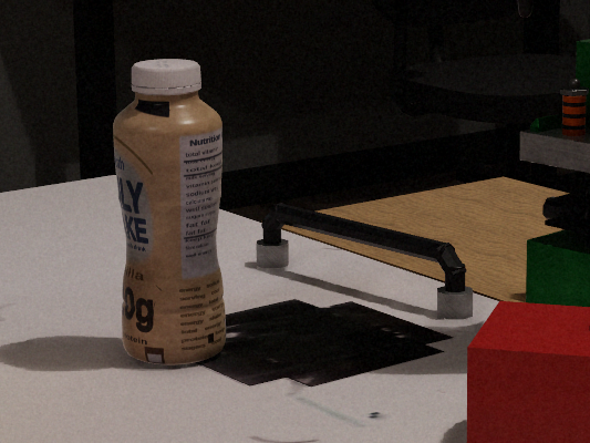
> How far off is the surface at <69, 281> from whoever took this picture in m? Round it. Reply in plain English.
The surface at <69, 281> lies at roughly 1.31 m from the camera.
> Distance of the bent black rod at <267, 254> from the lens in m? Round it. Reply in plain English.
From the lens, the bent black rod at <267, 254> is about 1.33 m away.
> So how far away from us is the surface at <169, 309> in this picture in m? Round it. Reply in plain English.
The surface at <169, 309> sits 1.11 m from the camera.
> Estimate the depth separation of the surface at <259, 291> relative to the surface at <180, 266>. (in m) Round it. Reply in plain English.
Seen from the camera, the surface at <259, 291> lies further off than the surface at <180, 266> by about 0.17 m.
> I'm wondering how far the bent black rod at <267, 254> is from the surface at <485, 340>. (in m) Round it. Reply in plain English.
distance from the surface at <485, 340> to the bent black rod at <267, 254> is roughly 0.42 m
